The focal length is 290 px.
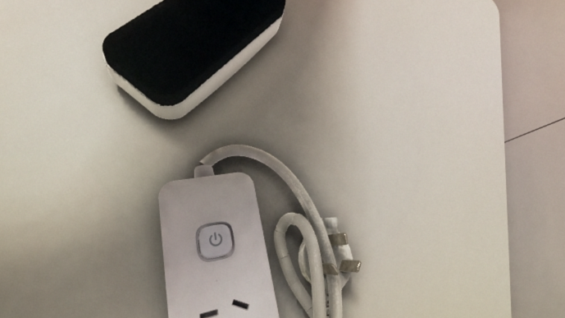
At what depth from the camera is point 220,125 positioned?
0.192 meters

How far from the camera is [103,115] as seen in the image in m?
0.173

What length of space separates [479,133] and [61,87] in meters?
0.321

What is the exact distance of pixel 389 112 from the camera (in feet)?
0.778

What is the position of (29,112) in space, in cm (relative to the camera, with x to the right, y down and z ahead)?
(-14.8, -2.7, 16.1)

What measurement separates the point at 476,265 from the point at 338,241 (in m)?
0.125

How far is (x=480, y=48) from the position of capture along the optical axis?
30.0 cm

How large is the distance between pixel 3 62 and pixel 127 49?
0.082 m

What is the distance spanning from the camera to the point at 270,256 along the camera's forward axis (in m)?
0.172

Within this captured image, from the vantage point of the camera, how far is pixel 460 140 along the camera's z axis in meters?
0.248

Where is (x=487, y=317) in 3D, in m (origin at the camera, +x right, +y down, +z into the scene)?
(0.137, 0.106, 0.199)

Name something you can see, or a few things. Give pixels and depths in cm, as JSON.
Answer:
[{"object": "white power strip", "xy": [227, 223], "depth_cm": 14.1}, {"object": "white electrical accessory", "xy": [315, 258], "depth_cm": 15.1}]

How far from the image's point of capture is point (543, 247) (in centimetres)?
20.4

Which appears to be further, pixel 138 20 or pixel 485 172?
pixel 485 172

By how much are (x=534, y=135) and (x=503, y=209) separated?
2.65 inches

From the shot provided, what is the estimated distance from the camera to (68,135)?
163 millimetres

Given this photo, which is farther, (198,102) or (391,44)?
(391,44)

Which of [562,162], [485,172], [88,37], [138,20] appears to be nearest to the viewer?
[138,20]
